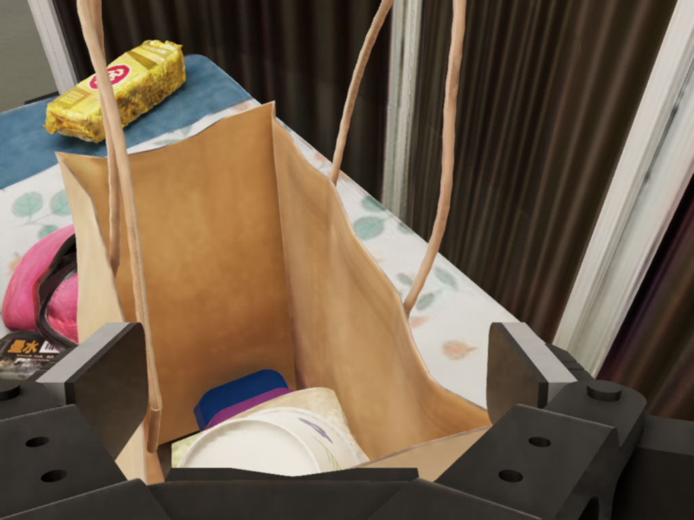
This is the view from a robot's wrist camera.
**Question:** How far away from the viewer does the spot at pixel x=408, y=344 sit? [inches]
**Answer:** Somewhere near 8.8 in.

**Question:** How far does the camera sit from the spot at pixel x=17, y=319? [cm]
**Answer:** That's 51.9 cm.

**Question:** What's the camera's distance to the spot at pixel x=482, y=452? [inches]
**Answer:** The spot at pixel x=482, y=452 sits about 2.9 in away.

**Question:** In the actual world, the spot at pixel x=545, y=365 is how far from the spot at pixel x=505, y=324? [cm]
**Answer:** Best guess: 2.4 cm.

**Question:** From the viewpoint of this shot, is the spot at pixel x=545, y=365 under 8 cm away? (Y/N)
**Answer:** N.

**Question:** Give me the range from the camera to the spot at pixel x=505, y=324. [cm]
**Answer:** About 13.9 cm.

